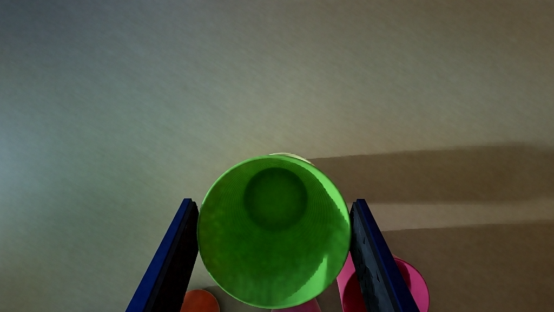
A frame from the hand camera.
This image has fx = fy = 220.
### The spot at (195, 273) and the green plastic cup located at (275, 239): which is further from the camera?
The spot at (195, 273)

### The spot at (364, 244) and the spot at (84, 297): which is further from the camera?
The spot at (84, 297)

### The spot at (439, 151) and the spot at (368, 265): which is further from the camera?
The spot at (439, 151)

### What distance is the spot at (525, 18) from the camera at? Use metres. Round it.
0.27 m

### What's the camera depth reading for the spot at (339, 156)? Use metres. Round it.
0.28 m

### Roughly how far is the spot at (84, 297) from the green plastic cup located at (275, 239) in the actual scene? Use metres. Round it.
0.30 m

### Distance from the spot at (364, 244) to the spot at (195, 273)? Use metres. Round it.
0.26 m

